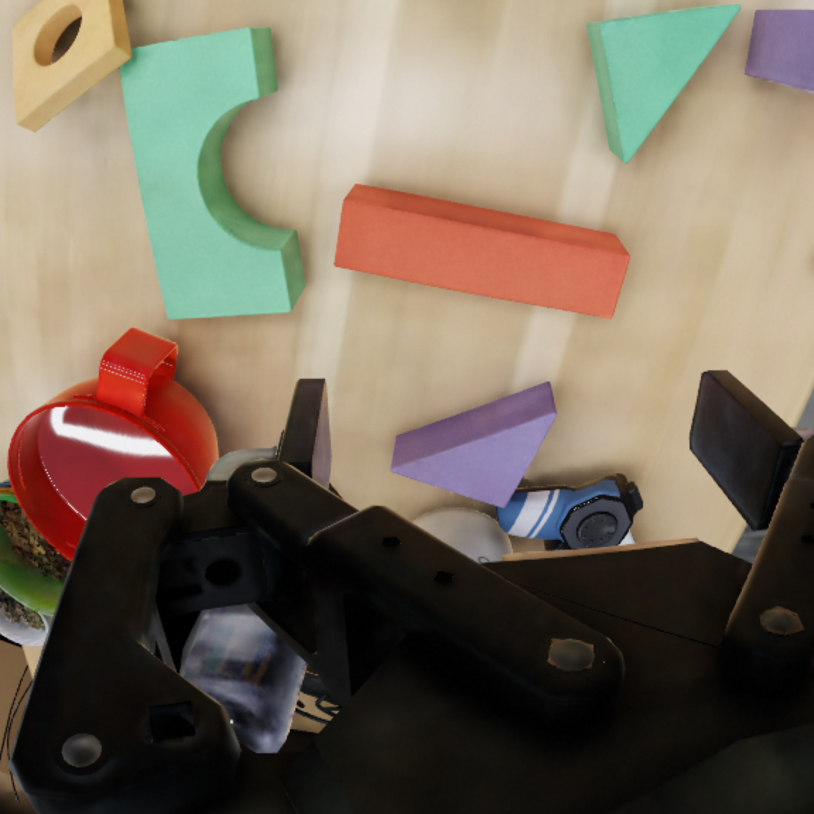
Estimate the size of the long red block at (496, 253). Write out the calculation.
Actual span ≈ 14.9 cm
Opposite edges: (339, 223), (623, 279)
Span in pixels = √((623 − 339)² + (279 − 223)²) = 289 px
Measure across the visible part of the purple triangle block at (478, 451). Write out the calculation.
Actual span ≈ 6.3 cm
Opposite edges: (464, 411), (499, 507)
Span in pixels = √((499 − 464)² + (507 − 411)²) = 102 px
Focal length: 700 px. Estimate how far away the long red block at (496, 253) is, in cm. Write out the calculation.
Depth = focal length × actual span / span in pixels = 700 × 14.9 / 289 = 36.1 cm
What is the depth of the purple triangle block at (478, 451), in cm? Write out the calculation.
Depth = focal length × actual span / span in pixels = 700 × 6.3 / 102 = 43.2 cm
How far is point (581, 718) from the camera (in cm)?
5.9
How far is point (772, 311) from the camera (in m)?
0.39
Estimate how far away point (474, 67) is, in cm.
35.0
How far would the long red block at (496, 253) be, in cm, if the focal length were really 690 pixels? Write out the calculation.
Depth = focal length × actual span / span in pixels = 690 × 14.9 / 289 = 35.6 cm
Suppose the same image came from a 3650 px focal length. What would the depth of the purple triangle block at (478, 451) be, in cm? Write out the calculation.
Depth = focal length × actual span / span in pixels = 3650 × 6.3 / 102 = 225.4 cm
